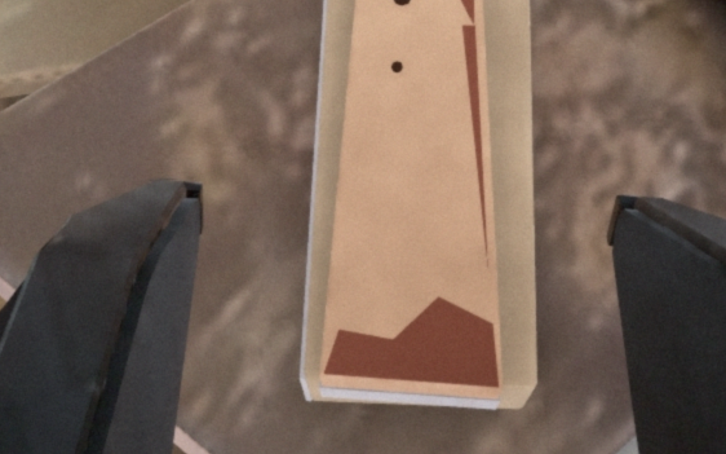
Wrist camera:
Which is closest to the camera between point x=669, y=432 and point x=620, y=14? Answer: point x=669, y=432
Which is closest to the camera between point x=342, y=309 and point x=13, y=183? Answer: point x=342, y=309
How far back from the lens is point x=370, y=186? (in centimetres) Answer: 12.6 centimeters
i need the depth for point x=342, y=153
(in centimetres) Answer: 12.8 centimeters
